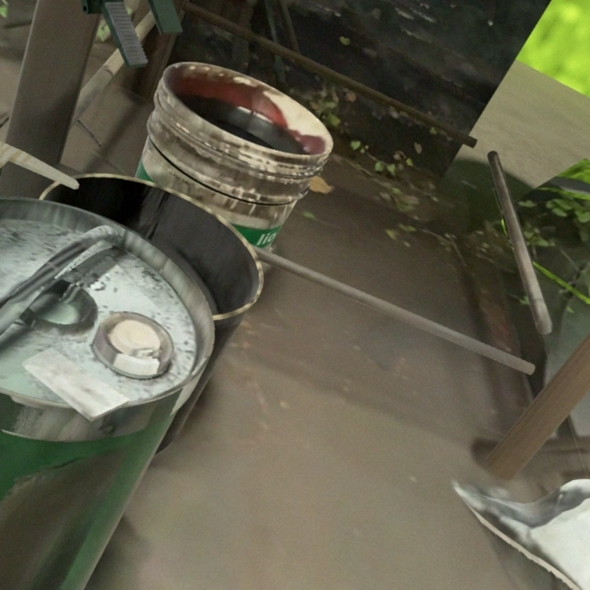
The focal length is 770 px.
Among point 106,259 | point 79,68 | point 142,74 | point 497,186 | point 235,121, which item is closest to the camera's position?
point 106,259

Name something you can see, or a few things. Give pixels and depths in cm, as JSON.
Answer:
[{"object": "grey flat plate", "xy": [72, 387], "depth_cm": 56.7}]

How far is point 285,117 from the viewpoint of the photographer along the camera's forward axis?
1374 millimetres

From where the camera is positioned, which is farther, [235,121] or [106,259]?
[235,121]

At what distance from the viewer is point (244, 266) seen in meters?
1.084

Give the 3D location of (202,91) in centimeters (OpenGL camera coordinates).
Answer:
(-16.2, 35.7, -134.7)

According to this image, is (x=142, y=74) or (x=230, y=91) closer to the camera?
(x=230, y=91)

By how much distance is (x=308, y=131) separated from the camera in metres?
1.346

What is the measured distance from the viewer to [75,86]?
1050 millimetres

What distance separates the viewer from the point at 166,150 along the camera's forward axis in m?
1.175

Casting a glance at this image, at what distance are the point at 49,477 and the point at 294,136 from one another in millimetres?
899

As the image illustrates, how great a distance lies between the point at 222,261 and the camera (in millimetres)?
1120

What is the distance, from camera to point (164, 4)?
0.734 metres

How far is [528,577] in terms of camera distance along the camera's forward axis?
3.787 ft

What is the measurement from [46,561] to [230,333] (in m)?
0.379

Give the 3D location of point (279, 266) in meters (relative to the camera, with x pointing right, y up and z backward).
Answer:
(-0.024, 0.045, -1.189)

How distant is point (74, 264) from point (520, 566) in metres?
0.835

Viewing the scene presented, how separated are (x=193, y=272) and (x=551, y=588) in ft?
2.301
